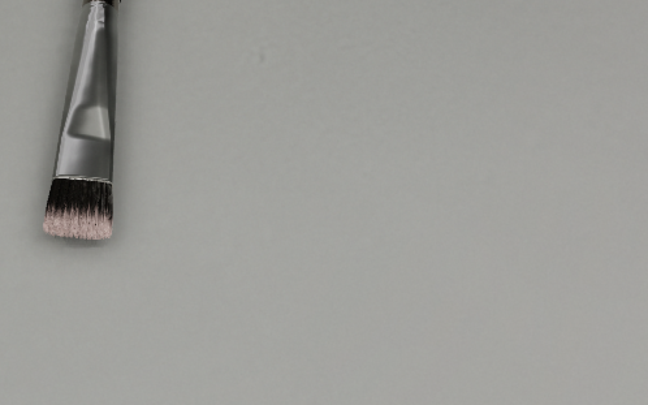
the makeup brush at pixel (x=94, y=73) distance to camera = 12.3 cm
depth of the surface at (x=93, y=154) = 11.7 cm
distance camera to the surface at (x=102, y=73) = 12.4 cm
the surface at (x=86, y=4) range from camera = 13.1 cm
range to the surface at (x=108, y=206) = 11.4 cm
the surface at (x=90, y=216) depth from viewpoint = 11.1 cm
